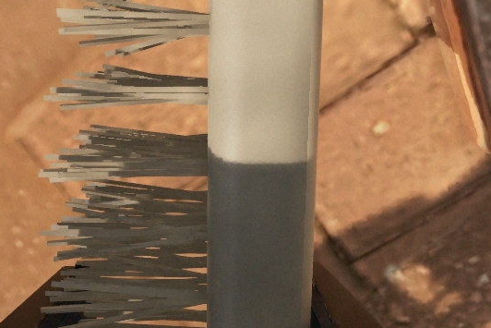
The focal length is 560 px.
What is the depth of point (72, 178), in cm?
7.1
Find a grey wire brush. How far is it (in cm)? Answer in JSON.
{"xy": [243, 113], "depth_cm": 6.6}
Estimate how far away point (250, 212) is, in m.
0.068
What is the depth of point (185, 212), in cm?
8.5
